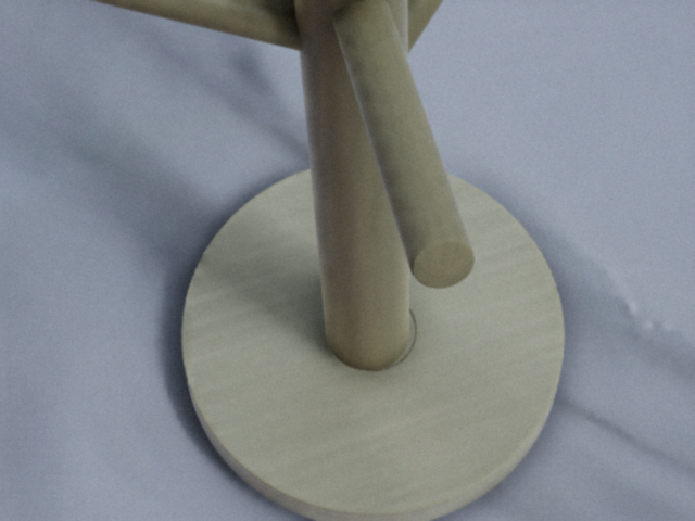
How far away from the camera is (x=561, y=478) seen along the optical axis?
524 millimetres

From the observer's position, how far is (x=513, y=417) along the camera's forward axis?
516 mm

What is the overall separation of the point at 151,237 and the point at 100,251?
1.3cm

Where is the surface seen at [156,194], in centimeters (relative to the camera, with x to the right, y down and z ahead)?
(-4.7, -1.6, 55.4)

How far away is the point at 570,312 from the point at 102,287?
11.4cm

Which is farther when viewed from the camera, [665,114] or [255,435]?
[665,114]

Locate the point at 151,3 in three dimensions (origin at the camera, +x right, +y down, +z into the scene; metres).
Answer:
(-0.034, -0.044, 0.384)

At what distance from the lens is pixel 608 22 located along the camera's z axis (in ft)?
1.877

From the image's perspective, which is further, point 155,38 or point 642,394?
point 155,38

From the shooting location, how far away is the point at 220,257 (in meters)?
0.533

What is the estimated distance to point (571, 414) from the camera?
530 mm

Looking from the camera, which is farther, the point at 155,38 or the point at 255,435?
the point at 155,38

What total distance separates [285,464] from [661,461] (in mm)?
89

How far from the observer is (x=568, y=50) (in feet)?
1.867

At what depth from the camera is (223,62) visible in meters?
0.568

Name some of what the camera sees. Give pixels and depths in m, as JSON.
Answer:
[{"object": "wooden mug tree stand", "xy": [384, 300], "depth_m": 0.486}]

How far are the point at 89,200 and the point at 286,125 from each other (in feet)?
0.173

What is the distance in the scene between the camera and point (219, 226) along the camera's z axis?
21.66 inches
